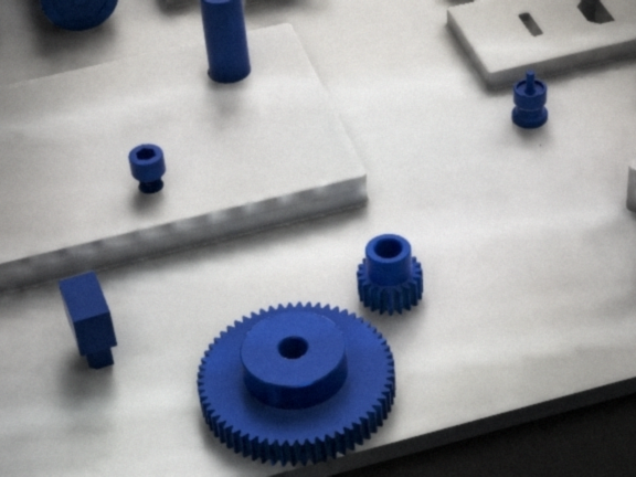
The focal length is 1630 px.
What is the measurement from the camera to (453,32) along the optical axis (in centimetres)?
66.7

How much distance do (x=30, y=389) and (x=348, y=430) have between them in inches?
4.32

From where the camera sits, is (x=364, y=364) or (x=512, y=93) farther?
(x=512, y=93)

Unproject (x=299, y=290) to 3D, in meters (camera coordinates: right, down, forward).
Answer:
(-0.006, 0.018, 0.560)

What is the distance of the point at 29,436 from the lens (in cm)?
51.8

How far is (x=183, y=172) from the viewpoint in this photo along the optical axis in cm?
59.1

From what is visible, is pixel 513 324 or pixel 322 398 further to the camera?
pixel 513 324

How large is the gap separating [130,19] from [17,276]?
16.8 cm

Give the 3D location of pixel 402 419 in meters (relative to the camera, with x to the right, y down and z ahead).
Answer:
(0.027, 0.057, 0.512)

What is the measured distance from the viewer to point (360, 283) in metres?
0.548

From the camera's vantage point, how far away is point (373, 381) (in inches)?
20.15

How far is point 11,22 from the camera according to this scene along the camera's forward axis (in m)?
0.699

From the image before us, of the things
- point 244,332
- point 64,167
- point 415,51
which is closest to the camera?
point 244,332

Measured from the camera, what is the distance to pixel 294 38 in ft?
2.135

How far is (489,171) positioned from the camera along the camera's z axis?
0.601 metres

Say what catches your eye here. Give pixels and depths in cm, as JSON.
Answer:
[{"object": "small blue gear", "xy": [379, 274], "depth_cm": 54.1}, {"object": "small blue fastener", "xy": [147, 167], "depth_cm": 57.4}, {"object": "blue cylinder", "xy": [219, 24], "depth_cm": 61.4}]

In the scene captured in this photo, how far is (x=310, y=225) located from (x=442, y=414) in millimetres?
103

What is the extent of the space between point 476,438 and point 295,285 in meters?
0.089
